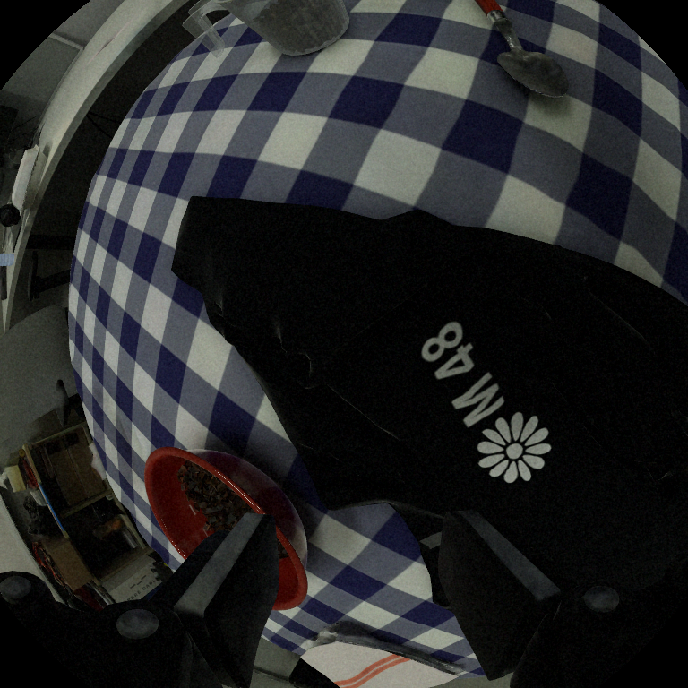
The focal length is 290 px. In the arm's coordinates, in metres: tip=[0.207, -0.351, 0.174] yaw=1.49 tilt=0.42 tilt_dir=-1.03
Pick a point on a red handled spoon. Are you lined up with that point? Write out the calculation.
Red handled spoon: pixel (522, 69)
Where the gripper would land: (411, 417)
Gap right in the image ≈ 0.081 m
Gap up in the image ≈ 0.220 m
Image right, in the arm's axes = (cos(yaw), sin(yaw)) = (cos(1.49), sin(1.49)) = (0.081, 0.997)
Image up, in the arm's axes = (-sin(yaw), cos(yaw)) = (-0.997, 0.081)
Move = gap right · image right + gap up · image up = 0.081 · (0.081, 0.997) + 0.220 · (-0.997, 0.081) = (-0.213, 0.099) m
New position = tip + move = (0.207, -0.351) + (-0.213, 0.099) = (-0.006, -0.252) m
Length of the move = √((-0.213)² + 0.099²) = 0.235 m
Lined up (within 0.02 m)? 0.235 ≥ 0.02, so no
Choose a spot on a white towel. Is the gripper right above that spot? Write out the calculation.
White towel: pixel (408, 667)
Where the gripper would land: (411, 417)
Gap right in the image ≈ 0.038 m
Gap up in the image ≈ -0.336 m
Image right, in the arm's axes = (cos(yaw), sin(yaw)) = (cos(1.49), sin(1.49)) = (0.081, 0.997)
Image up, in the arm's axes = (-sin(yaw), cos(yaw)) = (-0.997, 0.081)
Move = gap right · image right + gap up · image up = 0.038 · (0.081, 0.997) + (-0.336) · (-0.997, 0.081) = (0.338, 0.011) m
New position = tip + move = (0.207, -0.351) + (0.338, 0.011) = (0.545, -0.340) m
Length of the move = √(0.338² + 0.011²) = 0.338 m
Lined up (within 0.02 m)? 0.338 ≥ 0.02, so no
